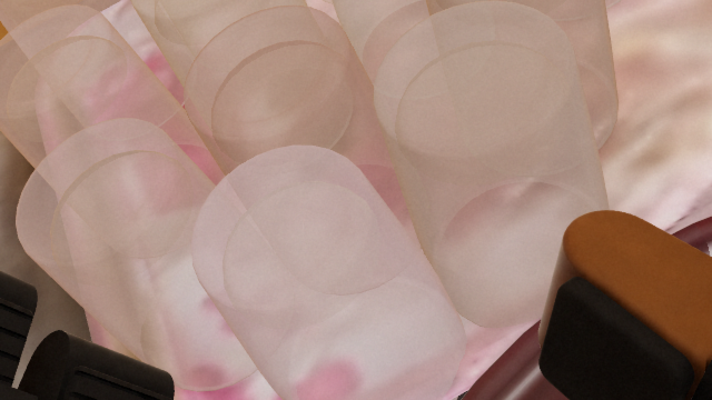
Depth-wise, the surface at 694,32 exceeds the drinking glass at 305,311 by 11.6 cm.
The surface at 592,289 has a depth from the camera of 11.5 cm.
The front-to-back separation from the surface at 600,336 back to the surface at 624,60 is 19.9 cm.
The image puts the surface at 605,167 at a depth of 29.0 cm.
In camera coordinates, the surface at 604,346 has a depth of 11.5 cm.
